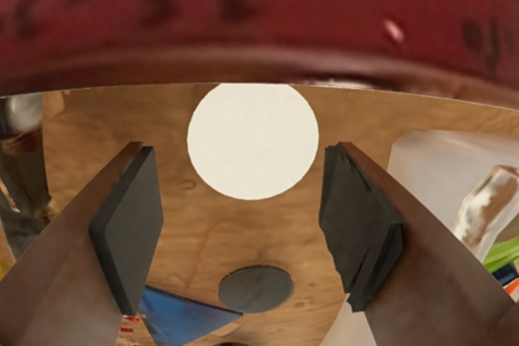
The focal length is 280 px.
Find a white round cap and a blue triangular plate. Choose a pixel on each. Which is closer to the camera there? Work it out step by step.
White round cap: at (255, 140), depth ≈ 8.4 cm
Blue triangular plate: at (168, 318), depth ≈ 12.5 cm
Comparison: 8.4 < 12.5
Closer to the camera: white round cap
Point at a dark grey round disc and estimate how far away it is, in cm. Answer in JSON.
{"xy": [245, 298], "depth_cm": 11.7}
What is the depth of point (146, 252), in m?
0.062
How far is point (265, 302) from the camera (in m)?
0.119
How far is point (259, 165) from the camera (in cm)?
8.7
